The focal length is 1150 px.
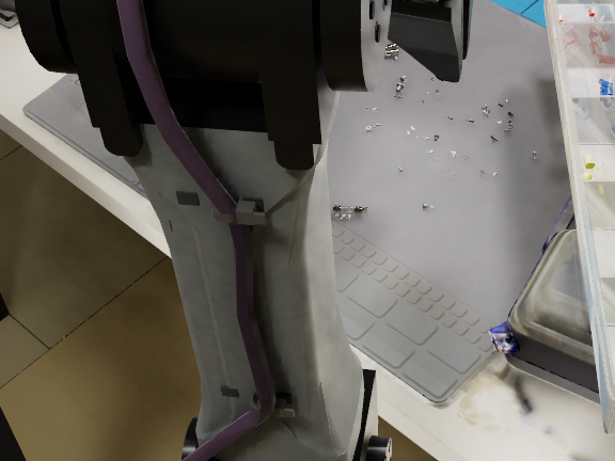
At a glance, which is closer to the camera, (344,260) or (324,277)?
(324,277)

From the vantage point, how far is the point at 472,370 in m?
0.68

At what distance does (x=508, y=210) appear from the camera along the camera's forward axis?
0.76 m

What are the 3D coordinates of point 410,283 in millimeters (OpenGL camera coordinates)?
(64, -33, -720)

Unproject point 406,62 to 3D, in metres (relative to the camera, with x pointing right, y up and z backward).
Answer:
(0.074, 0.126, -0.864)

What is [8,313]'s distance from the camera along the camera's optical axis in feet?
5.80

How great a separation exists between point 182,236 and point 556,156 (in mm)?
478

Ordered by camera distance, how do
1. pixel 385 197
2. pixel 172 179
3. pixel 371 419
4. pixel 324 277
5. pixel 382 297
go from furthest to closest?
pixel 385 197, pixel 382 297, pixel 371 419, pixel 324 277, pixel 172 179

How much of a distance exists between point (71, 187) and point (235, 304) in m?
1.63

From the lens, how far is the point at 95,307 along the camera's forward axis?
177.1 cm

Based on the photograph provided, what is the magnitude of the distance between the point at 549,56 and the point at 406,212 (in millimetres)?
183

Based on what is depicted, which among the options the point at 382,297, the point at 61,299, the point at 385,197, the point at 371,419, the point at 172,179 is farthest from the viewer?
the point at 61,299

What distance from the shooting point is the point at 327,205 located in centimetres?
39.7

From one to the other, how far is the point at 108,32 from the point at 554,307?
0.38 meters

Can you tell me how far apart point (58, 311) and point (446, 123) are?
3.574 ft

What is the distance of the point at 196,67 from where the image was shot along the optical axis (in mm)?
301

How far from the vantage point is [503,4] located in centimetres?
89.0

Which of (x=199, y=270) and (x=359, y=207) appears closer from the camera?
(x=199, y=270)

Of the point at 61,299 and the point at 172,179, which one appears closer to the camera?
the point at 172,179

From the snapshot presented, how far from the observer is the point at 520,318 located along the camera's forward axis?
24.66 inches

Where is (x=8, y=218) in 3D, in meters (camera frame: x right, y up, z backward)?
(-0.503, 0.021, -1.915)

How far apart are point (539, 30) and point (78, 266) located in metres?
1.13

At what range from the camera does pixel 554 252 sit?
2.113ft
